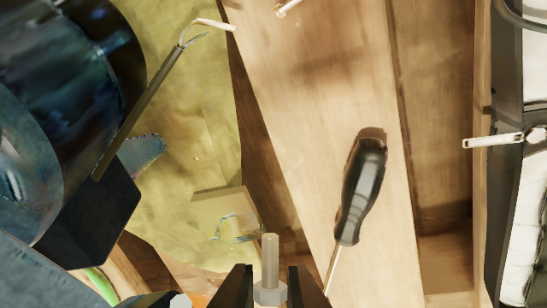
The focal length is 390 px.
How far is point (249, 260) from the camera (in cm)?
37.1
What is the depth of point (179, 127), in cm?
29.2
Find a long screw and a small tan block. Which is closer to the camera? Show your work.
Long screw: pixel (281, 8), depth ≈ 23.0 cm
Small tan block: pixel (215, 217), depth ≈ 32.5 cm
Compare the depths: 23.0 < 32.5
Answer: long screw
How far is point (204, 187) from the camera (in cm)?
32.2
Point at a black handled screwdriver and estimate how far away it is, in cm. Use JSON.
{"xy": [364, 186], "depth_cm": 27.5}
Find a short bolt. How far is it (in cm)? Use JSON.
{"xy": [278, 289], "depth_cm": 10.8}
